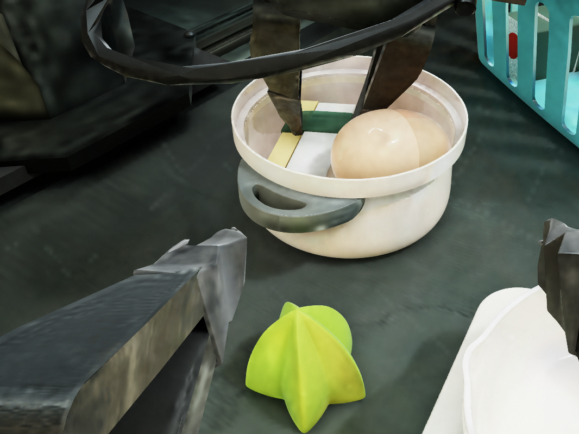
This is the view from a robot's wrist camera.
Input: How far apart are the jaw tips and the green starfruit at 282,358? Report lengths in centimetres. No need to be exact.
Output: 11 centimetres.
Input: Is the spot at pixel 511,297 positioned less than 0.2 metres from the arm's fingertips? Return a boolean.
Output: True
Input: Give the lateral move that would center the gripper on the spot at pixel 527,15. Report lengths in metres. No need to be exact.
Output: Close to 0.10 metres to the right.
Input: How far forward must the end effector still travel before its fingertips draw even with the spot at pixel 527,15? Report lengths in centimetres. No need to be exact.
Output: 25 centimetres or so.
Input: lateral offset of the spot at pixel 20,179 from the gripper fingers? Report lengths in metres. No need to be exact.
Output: 0.18 metres to the left, roughly.
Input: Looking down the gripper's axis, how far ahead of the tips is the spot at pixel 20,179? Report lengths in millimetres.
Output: About 163 millimetres.
